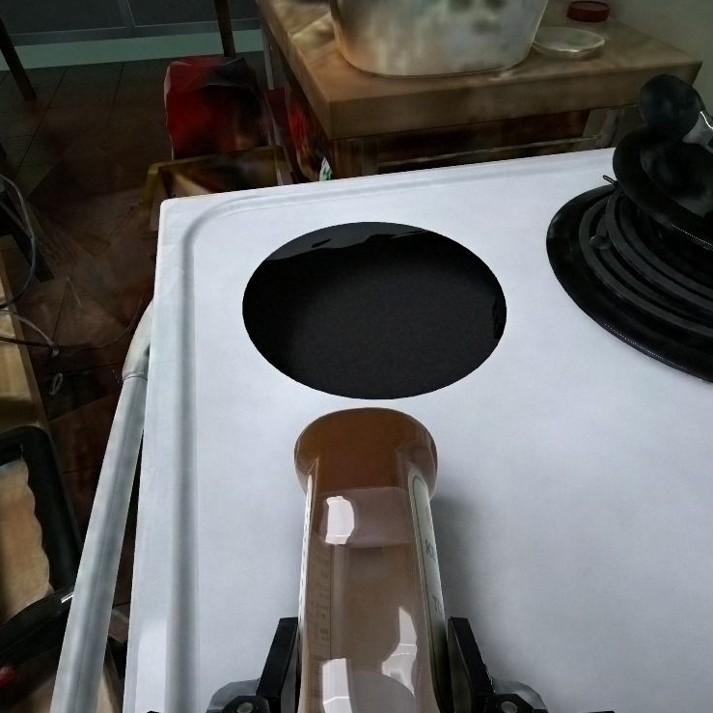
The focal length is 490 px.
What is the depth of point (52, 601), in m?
0.301
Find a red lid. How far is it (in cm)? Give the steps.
Location: (589, 11)
Edge pixels: (567, 9), (608, 13)
Size in the image = sqrt((608 - 567)**2 + (13 - 9)**2) = 41 px
True size ~ 6.3 cm
Depth = focal length * true size / size in the image = 490 * 6.3 / 41 = 75.3 cm
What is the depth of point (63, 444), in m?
1.271
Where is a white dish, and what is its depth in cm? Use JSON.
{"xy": [561, 41], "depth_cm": 69.6}
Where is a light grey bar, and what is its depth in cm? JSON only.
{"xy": [130, 418], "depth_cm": 34.6}
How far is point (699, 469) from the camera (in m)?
0.250
